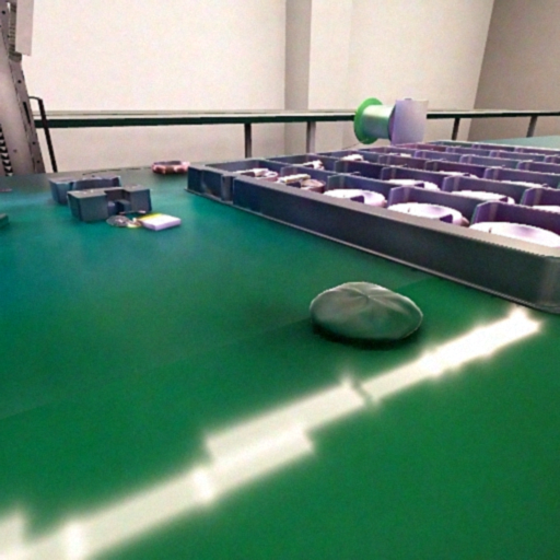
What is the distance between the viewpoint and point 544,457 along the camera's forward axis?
9.5cm

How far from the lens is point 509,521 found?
0.264 feet

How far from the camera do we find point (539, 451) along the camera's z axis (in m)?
0.10

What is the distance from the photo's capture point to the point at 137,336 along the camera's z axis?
0.14m

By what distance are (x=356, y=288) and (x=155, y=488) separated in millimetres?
101

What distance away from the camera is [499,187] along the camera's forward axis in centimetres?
30.1

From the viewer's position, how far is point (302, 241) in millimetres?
239

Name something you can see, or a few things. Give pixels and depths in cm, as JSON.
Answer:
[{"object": "dark grey holder jig", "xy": [108, 197], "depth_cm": 28.8}, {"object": "pink round watch case", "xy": [155, 167], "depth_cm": 43.8}, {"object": "green reel", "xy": [386, 125], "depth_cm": 57.9}]

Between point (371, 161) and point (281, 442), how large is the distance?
422 millimetres

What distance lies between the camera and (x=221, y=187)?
1.044 feet

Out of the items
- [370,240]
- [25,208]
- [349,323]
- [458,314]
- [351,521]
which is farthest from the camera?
[25,208]

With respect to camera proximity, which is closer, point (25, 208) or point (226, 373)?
point (226, 373)

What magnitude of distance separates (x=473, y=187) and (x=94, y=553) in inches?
12.99

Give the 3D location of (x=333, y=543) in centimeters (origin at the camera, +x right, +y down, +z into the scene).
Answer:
(1.0, 5.0, 7.6)

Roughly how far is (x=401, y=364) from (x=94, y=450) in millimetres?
91

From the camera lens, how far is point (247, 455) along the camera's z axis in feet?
0.31

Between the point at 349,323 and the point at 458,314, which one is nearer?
the point at 349,323

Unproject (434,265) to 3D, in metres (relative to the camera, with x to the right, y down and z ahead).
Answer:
(0.074, -0.007, 0.192)
